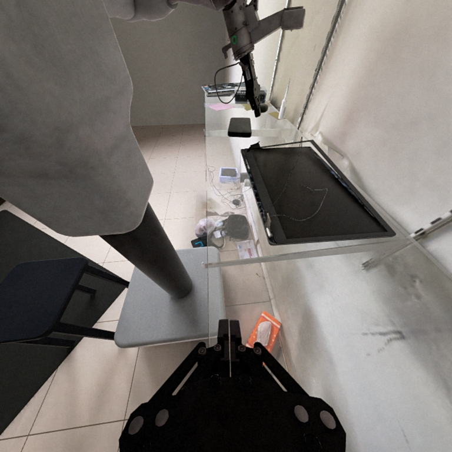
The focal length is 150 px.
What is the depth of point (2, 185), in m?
0.174
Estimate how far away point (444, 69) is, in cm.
21.6
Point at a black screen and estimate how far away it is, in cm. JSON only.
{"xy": [309, 208], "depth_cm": 28.7}
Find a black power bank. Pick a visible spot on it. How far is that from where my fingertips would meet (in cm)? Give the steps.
Where the fingertips would meet: at (229, 322), depth ≈ 13.2 cm
Black power bank: at (235, 126), depth ≈ 52.4 cm
Forward = object depth − fingertip depth = 52.4 − 13.2 = 39.2 cm
Right of the fingertips ≈ 3.0 cm
Down from the fingertips ≈ -44.1 cm
Total distance = √(forward² + right² + down²) = √(39.2² + 3.0² + (-44.1)²) = 59.1 cm
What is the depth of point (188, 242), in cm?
126.6
